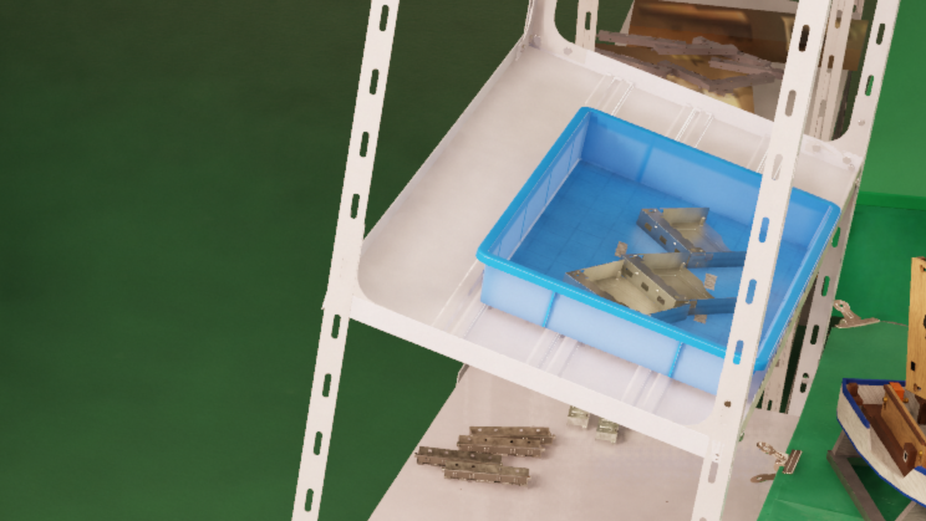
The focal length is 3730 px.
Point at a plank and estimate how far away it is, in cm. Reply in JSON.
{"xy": [922, 350], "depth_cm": 472.7}
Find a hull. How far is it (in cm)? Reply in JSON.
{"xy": [853, 415], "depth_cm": 482.1}
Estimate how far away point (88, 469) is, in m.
6.193
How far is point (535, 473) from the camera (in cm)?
504.2
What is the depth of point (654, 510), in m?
4.980
